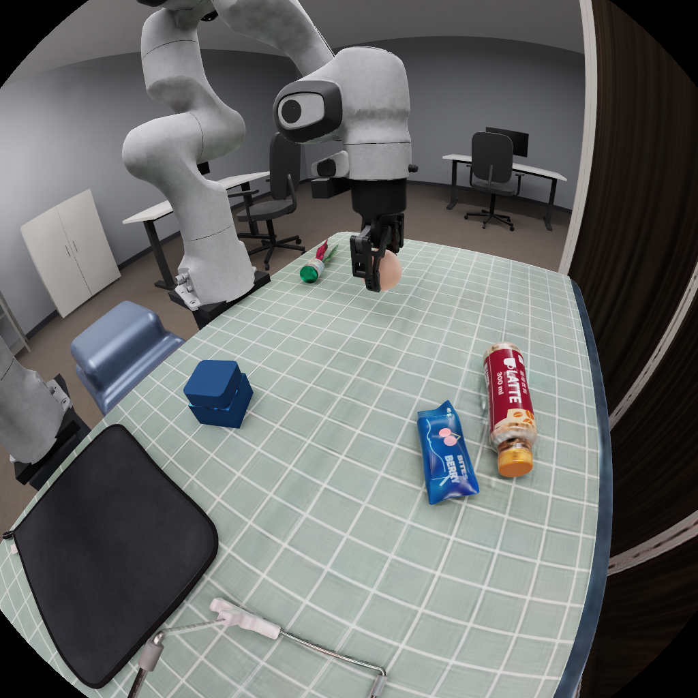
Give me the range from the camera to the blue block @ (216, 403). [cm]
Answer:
~32.5 cm
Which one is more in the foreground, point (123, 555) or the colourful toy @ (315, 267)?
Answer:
point (123, 555)
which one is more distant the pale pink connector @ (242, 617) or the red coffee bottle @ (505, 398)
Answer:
the red coffee bottle
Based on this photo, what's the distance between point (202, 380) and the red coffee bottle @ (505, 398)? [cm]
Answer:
~35.5 cm
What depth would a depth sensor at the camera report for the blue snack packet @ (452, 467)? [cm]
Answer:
~27.0 cm
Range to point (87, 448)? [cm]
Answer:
~31.6 cm
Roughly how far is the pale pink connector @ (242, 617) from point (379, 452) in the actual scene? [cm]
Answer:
~22.4 cm
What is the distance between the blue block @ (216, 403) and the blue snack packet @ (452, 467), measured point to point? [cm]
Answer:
~27.0 cm
